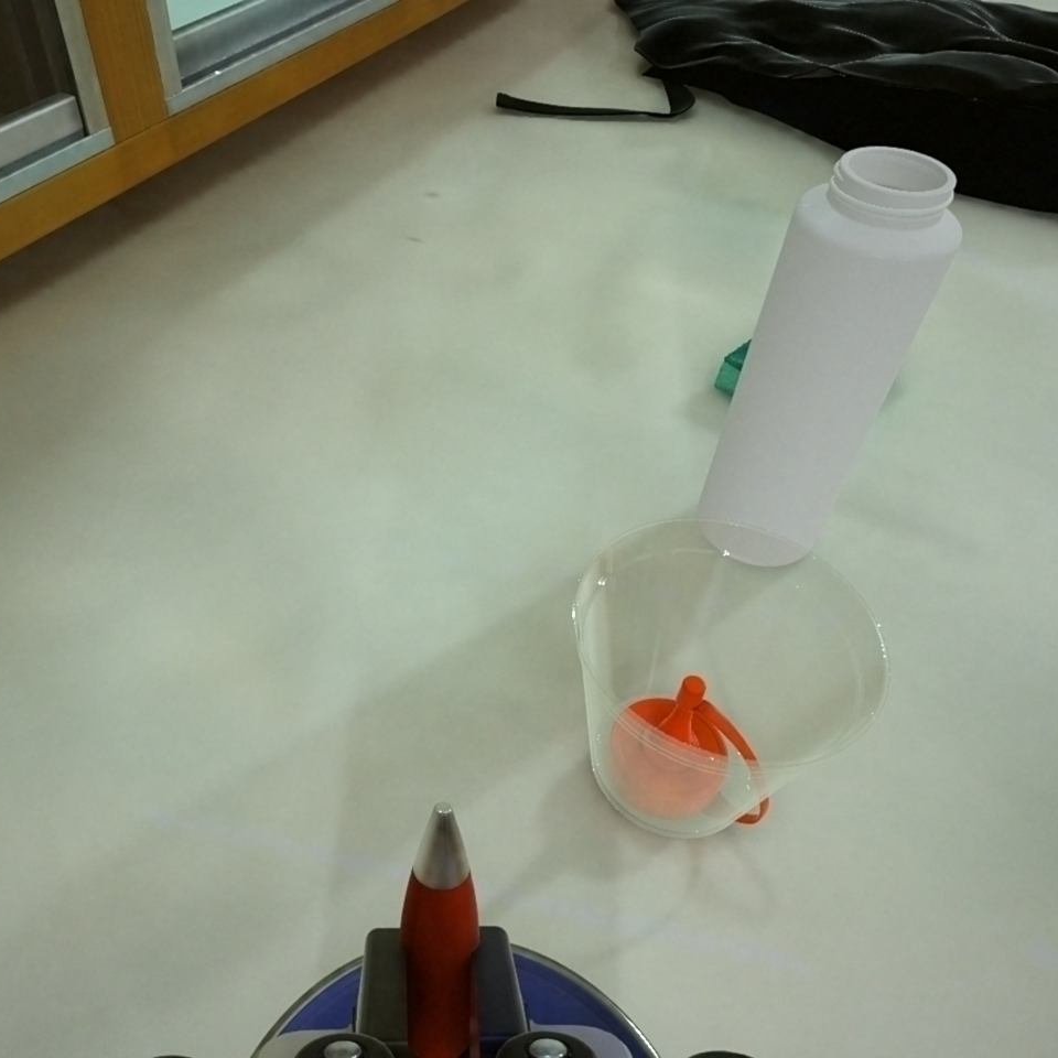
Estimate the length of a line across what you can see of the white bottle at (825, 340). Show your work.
Physical size ~ 5.1 cm
Edges: (758, 318), (900, 365)
Apparent size = sqrt((900 - 758)**2 + (365 - 318)**2) = 150 px
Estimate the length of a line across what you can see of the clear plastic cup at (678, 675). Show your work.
Physical size ~ 9.4 cm
Edges: (588, 735), (838, 572)
Apparent size = sqrt((838 - 588)**2 + (735 - 572)**2) = 298 px
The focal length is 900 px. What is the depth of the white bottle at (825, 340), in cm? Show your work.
Distance = focal length * physical size / apparent size = 900 * 5.1 / 150 = 30.6 cm
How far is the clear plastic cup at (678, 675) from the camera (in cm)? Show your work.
Distance = focal length * physical size / apparent size = 900 * 9.4 / 298 = 28.4 cm
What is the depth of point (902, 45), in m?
0.730
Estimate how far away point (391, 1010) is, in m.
0.117
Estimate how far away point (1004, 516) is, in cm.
41.6
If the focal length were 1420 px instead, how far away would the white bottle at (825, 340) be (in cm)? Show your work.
Distance = focal length * physical size / apparent size = 1420 * 5.1 / 150 = 48.3 cm
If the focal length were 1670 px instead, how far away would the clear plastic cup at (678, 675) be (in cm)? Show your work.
Distance = focal length * physical size / apparent size = 1670 * 9.4 / 298 = 52.7 cm
